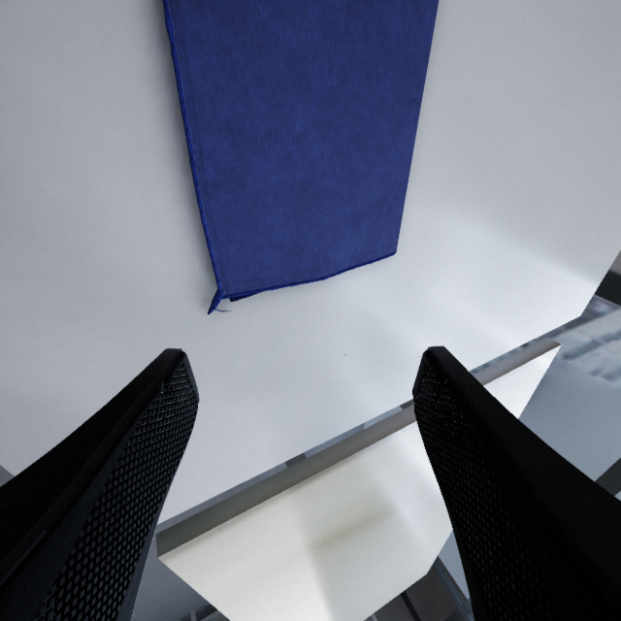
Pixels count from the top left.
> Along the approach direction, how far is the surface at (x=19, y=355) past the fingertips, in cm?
5.8 centimeters
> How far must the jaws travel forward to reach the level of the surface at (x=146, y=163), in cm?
9.7 centimeters
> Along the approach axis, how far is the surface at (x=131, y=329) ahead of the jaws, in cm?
8.2 centimeters
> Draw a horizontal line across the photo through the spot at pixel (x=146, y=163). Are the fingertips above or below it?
Below
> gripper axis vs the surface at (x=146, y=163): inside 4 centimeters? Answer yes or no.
No
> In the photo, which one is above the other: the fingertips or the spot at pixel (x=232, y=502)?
The fingertips
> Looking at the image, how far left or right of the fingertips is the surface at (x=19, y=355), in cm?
Left by 15.7 centimeters
